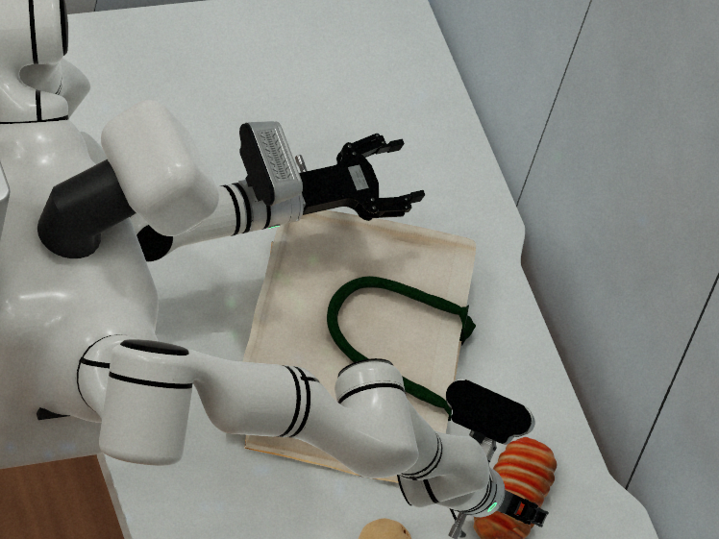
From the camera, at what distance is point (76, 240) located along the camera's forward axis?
385.7 centimetres

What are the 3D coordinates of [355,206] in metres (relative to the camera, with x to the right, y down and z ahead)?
(-0.005, -0.072, 4.455)

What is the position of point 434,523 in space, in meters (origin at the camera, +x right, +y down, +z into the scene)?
(0.084, 0.284, 4.390)

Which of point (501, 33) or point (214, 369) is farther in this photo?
point (501, 33)

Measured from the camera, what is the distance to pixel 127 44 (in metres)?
4.753

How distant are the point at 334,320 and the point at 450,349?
137mm

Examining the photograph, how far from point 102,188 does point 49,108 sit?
0.539 ft

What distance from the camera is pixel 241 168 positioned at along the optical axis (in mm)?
4665

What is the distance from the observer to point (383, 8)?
4.879 metres

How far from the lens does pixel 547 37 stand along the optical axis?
457.7 cm

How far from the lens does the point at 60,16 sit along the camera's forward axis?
395.3 cm

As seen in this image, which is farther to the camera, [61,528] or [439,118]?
[61,528]

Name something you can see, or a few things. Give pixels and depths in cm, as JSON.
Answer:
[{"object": "cream handbag", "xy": [402, 290], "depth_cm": 450.2}]

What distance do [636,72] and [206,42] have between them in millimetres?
656

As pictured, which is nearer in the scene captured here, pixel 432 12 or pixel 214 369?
pixel 214 369

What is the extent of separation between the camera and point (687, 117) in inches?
167.15

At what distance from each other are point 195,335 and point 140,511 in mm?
262

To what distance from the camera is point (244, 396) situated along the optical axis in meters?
3.744
